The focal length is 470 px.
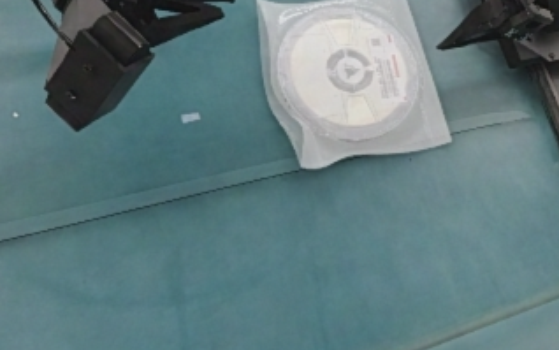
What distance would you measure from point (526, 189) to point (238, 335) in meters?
0.386

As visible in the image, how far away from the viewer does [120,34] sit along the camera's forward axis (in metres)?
0.276

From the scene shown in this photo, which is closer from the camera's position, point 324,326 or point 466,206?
point 324,326

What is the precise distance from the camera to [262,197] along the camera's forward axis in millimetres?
532

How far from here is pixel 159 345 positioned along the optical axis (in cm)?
49.4

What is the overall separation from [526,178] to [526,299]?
0.149m

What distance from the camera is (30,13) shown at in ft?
1.816

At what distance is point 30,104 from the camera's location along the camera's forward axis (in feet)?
1.746

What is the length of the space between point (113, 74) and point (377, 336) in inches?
14.96

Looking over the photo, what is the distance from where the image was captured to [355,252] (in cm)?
52.8

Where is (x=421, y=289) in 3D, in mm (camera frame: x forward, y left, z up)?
(525, -165, -127)

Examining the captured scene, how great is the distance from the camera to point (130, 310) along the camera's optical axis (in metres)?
0.498

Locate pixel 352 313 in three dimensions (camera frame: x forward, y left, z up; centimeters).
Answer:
(51.4, -8.5, -14.6)

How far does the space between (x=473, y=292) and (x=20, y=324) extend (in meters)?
0.457

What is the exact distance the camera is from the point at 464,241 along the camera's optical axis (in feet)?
1.777
